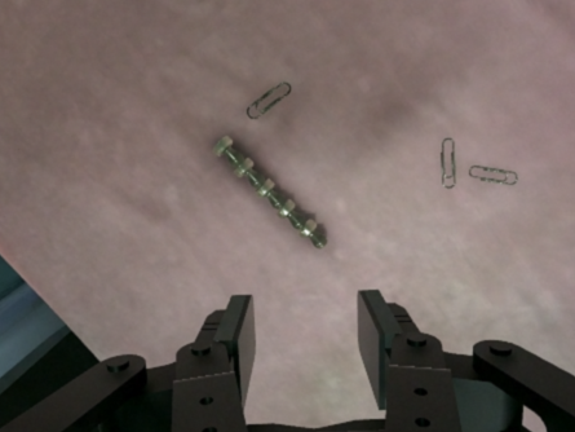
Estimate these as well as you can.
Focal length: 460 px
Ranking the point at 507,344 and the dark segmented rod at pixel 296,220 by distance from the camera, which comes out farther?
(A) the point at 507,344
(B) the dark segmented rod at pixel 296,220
(B)
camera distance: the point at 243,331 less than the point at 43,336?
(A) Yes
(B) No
(A)
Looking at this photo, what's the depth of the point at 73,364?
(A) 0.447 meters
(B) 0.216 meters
(A)
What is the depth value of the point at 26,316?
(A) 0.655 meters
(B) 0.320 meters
(A)
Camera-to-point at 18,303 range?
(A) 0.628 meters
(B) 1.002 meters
(A)
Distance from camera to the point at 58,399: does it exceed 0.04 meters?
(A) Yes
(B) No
(A)
